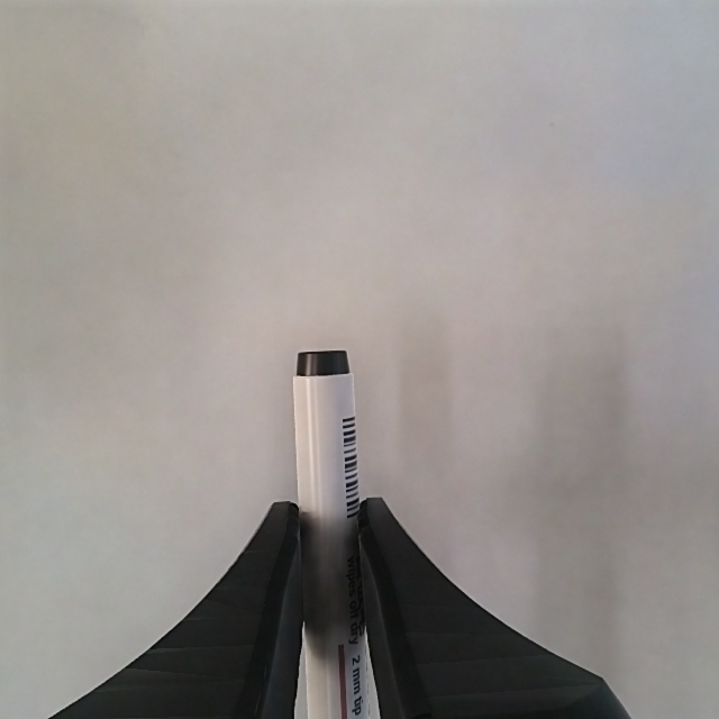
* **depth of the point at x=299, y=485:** 111 mm.
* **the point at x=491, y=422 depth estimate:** 161 mm.
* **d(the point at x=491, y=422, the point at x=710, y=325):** 77 mm.
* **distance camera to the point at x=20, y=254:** 154 mm.
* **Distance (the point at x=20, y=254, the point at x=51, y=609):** 102 mm.
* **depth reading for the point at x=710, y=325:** 167 mm.
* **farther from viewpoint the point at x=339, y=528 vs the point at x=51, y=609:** The point at x=51, y=609.
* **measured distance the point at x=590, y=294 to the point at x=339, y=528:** 109 mm.
